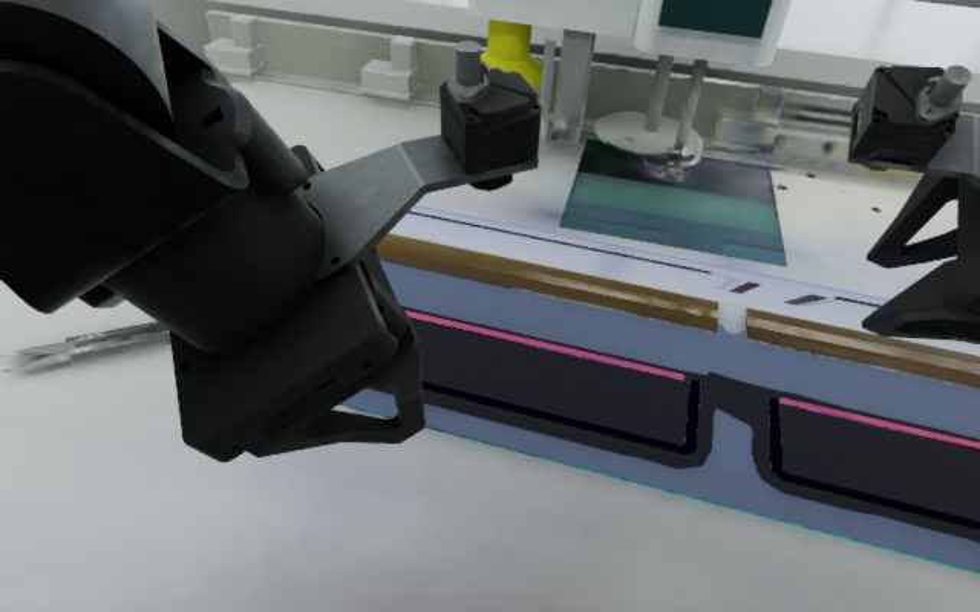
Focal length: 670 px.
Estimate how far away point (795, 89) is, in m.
0.720
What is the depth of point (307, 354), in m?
0.190
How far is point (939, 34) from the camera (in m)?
1.166
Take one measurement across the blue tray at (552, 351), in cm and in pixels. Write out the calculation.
Physical span ~ 12.9 cm
Edges: (656, 487), (715, 264)
Apparent span = sqrt((715 - 656)**2 + (487 - 264)**2) = 231 px
